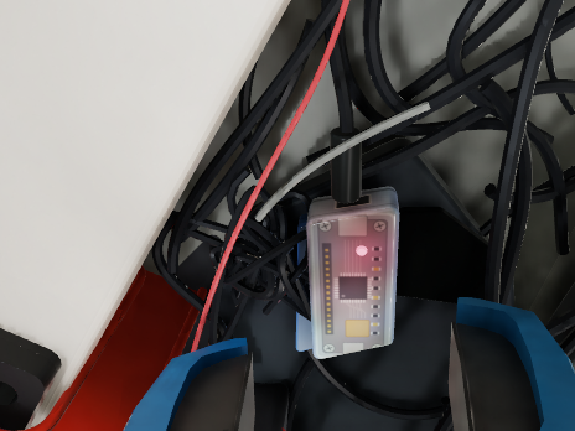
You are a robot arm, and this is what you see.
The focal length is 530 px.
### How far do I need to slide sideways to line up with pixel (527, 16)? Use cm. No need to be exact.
right by 6

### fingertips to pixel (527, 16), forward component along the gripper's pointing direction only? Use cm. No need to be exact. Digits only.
7

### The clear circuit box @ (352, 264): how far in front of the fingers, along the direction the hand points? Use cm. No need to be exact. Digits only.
4

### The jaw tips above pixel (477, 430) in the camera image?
yes

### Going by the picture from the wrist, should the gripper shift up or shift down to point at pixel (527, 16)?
up

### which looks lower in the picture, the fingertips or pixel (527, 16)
the fingertips

